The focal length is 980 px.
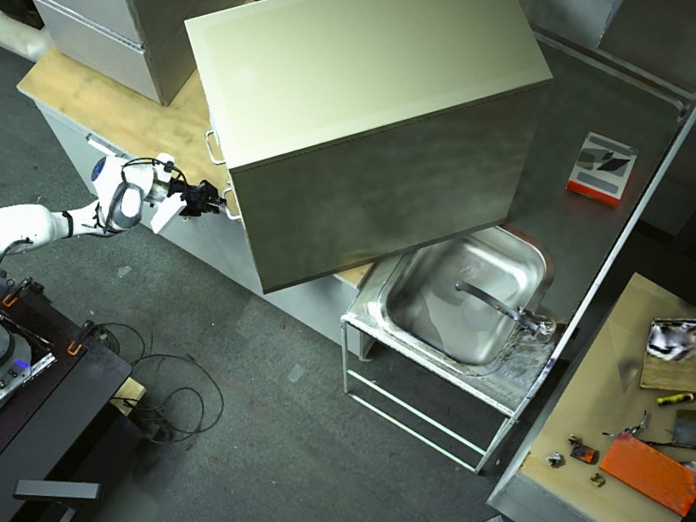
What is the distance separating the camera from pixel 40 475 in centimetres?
271.0

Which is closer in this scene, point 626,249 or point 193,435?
point 193,435

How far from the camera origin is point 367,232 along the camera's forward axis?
2.530 meters

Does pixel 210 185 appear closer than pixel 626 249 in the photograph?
Yes

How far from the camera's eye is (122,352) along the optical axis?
11.758 feet

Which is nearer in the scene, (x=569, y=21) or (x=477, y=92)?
(x=477, y=92)

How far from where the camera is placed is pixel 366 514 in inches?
132.35

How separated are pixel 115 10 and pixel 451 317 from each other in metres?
1.257

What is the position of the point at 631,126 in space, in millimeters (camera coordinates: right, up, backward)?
(846, 402, -2902)

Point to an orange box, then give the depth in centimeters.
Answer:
(640,464), 246.9 centimeters

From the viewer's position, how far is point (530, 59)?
208.3cm

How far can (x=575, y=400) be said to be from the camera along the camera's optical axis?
8.510ft

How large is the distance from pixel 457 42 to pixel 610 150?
2.924 feet

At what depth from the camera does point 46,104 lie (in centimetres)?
295.1

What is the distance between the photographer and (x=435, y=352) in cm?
264.9

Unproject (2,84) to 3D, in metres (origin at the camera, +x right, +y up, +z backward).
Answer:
(-1.418, 0.726, -4.007)

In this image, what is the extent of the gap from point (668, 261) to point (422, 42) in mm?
1959

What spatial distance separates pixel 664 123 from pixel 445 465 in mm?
1377
